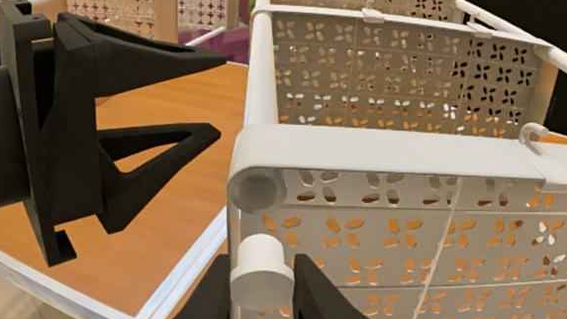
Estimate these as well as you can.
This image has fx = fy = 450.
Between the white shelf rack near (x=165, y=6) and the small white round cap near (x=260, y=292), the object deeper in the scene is the white shelf rack.
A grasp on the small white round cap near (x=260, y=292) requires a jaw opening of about 1.6 cm.
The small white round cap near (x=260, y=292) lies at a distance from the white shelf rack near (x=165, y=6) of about 74.5 cm.
